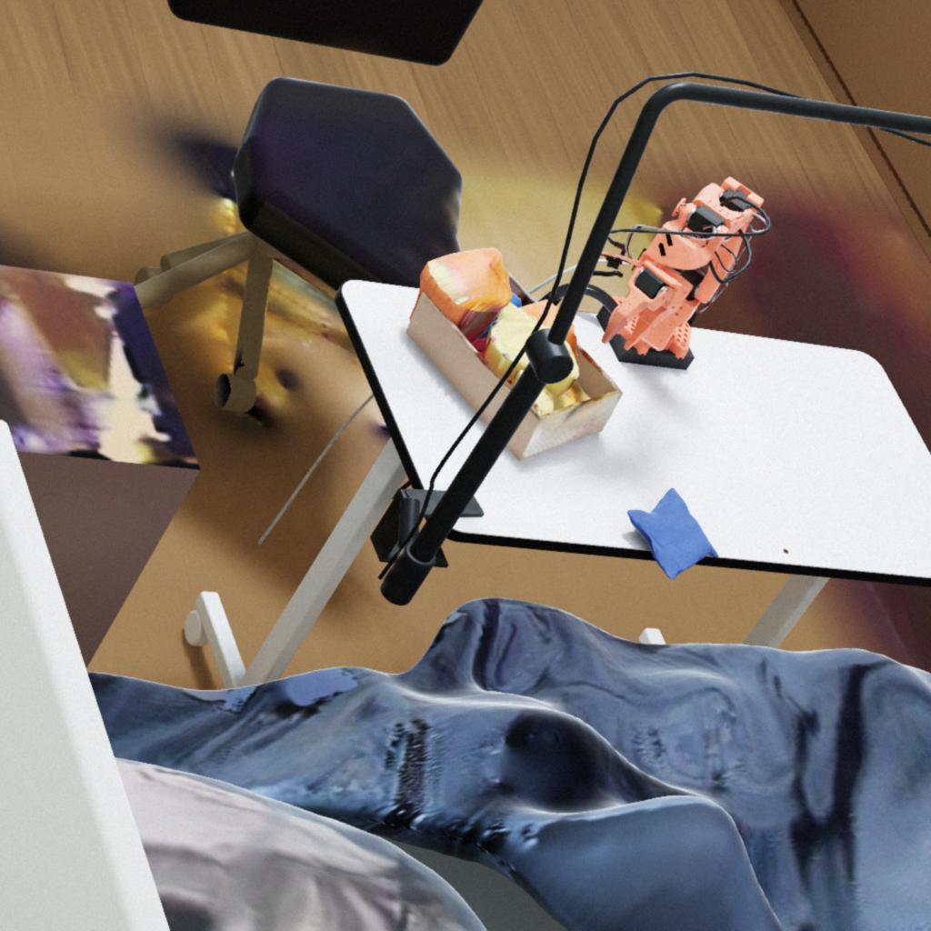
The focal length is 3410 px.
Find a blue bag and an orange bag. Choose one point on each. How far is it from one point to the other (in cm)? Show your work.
Blue bag: pixel (671, 553), depth: about 379.6 cm
Orange bag: pixel (476, 283), depth: about 383.8 cm
Difference in the image plane: about 37.2 cm
Depth difference = 383.8 - 379.6 = 4.2 cm
Straight-line distance = sqrt(difference in the image plane^2 + depth difference^2) = sqrt(37.2^2 + 4.2^2) = 37.4 cm
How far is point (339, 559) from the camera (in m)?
3.946
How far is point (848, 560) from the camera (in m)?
3.976
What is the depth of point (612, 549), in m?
3.789
